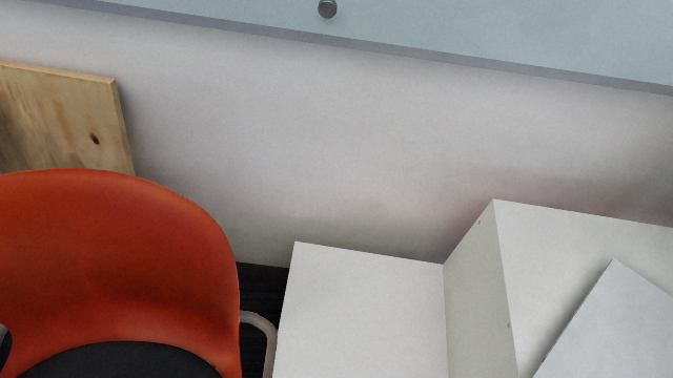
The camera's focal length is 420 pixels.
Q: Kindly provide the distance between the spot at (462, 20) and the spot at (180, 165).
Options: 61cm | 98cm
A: 61cm
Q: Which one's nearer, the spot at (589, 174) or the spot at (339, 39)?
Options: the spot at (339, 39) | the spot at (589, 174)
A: the spot at (339, 39)
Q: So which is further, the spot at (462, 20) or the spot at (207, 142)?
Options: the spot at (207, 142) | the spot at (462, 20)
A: the spot at (207, 142)
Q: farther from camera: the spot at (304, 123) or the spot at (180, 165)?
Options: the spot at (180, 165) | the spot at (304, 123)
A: the spot at (180, 165)
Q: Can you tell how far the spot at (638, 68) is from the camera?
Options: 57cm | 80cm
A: 57cm
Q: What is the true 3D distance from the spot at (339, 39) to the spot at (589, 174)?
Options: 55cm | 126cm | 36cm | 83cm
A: 55cm
